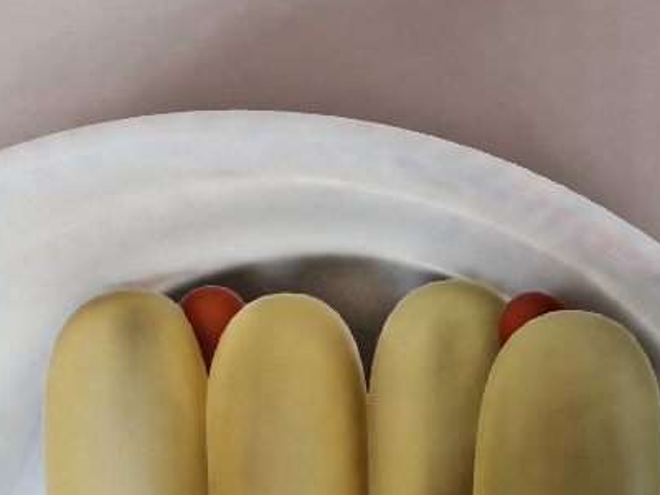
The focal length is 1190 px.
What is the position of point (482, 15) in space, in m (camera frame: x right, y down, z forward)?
(0.017, -0.026, 0.134)

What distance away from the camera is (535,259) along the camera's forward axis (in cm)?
11.5

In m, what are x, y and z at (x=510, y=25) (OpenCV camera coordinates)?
(0.020, -0.025, 0.134)

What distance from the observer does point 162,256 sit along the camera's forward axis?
0.125 m

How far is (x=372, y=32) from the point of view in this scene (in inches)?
5.37

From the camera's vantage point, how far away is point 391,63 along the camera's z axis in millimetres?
136

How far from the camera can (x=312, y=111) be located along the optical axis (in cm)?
13.9

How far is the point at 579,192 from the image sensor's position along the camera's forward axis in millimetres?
135

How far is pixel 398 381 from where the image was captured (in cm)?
12.0

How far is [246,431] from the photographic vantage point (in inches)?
4.76

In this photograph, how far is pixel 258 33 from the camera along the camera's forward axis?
138 millimetres

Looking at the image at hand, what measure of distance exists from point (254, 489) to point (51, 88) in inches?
2.10

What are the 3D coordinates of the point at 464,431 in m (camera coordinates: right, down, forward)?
(0.013, 0.018, 0.116)

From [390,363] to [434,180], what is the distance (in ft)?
0.113

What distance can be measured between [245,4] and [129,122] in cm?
4.9

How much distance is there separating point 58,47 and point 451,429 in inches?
2.54
